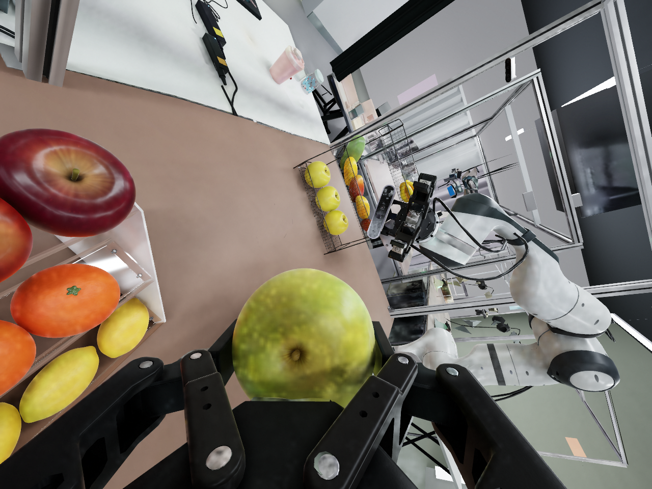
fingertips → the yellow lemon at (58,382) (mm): 350
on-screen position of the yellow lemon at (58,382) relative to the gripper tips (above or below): below
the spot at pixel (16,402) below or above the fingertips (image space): below
